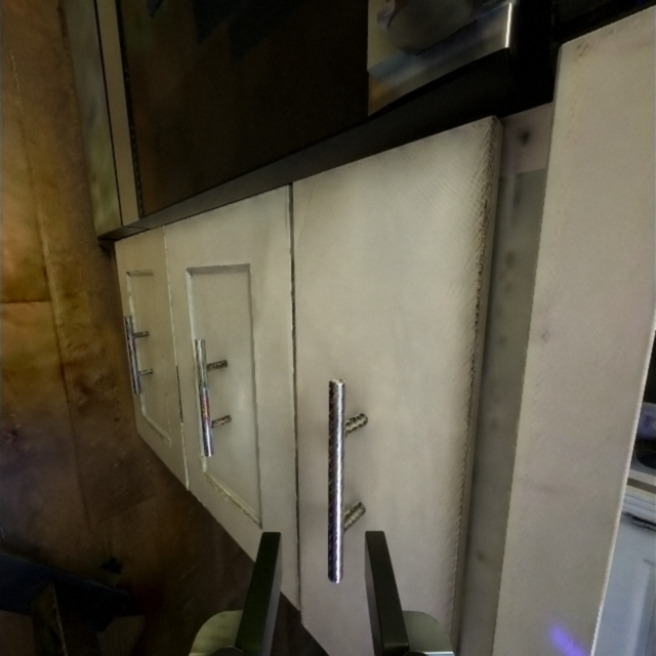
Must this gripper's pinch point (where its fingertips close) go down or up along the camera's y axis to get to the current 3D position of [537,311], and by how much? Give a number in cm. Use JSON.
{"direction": "up", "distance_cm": 9.5}

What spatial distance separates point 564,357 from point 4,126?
0.956 meters

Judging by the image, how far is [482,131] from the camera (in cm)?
14.7

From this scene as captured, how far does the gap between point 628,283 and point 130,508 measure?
1.105 m

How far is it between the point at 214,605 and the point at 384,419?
1346 mm

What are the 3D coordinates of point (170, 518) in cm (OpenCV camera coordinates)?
(-48.8, 58.9, 90.5)

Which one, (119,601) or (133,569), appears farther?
(133,569)

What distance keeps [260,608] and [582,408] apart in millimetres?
141

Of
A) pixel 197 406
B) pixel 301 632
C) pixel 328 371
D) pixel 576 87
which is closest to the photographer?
pixel 576 87

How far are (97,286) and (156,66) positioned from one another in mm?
544

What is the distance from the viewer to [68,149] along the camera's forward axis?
2.115 ft

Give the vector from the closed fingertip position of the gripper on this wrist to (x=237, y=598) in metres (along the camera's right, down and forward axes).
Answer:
(-0.351, 0.960, 1.017)

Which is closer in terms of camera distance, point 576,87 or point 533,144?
point 576,87

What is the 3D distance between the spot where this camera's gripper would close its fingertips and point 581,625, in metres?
0.128

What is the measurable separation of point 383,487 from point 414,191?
0.205m

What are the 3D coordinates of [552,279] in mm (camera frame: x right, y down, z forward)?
(96, -21, 124)

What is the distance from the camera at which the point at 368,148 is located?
0.684 feet

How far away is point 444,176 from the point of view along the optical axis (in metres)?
0.162

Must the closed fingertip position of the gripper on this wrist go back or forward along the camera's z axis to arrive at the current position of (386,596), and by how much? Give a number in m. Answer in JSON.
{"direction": "back", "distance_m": 0.027}

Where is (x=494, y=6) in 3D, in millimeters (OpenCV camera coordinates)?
(68, -131, 119)

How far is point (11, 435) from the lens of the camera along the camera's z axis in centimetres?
62.9

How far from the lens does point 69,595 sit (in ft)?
2.067

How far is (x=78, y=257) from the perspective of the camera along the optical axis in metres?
0.677

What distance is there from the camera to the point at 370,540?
4.23 inches

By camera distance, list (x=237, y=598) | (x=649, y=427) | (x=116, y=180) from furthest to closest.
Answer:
(x=237, y=598) > (x=116, y=180) > (x=649, y=427)

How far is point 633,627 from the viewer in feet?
2.026

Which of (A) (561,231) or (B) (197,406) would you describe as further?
(B) (197,406)
